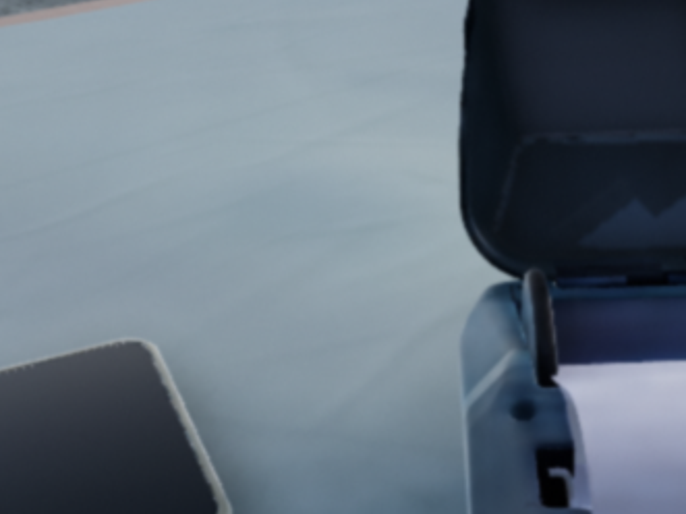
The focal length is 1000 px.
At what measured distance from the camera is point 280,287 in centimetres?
28.9

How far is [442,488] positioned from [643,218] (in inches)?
2.75

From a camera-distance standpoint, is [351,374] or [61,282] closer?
[351,374]

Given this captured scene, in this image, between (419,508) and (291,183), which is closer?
(419,508)

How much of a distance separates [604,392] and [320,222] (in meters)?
0.201

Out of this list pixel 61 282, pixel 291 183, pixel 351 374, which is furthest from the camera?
pixel 291 183

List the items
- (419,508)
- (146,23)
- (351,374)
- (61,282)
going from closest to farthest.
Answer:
(419,508), (351,374), (61,282), (146,23)

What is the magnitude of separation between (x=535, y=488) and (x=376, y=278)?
0.520ft

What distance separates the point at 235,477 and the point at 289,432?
18mm

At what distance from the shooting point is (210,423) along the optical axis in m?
0.230

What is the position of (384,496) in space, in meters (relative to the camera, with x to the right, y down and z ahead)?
(0.008, 0.048, 0.202)

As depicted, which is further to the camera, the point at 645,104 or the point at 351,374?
the point at 351,374

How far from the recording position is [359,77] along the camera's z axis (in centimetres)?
48.2

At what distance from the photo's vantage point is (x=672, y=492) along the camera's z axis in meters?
0.119

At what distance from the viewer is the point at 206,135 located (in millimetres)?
418

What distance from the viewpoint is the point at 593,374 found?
157 millimetres

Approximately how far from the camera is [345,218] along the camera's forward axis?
0.330 meters

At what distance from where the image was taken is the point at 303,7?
0.645 m

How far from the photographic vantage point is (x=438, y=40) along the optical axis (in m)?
0.543

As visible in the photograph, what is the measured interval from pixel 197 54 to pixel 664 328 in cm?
40.2

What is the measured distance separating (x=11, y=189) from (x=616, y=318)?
25.7cm

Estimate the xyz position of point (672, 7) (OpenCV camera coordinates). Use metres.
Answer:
(0.067, -0.051, 0.197)

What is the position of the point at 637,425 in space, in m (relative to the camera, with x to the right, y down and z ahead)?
(0.037, 0.021, 0.125)
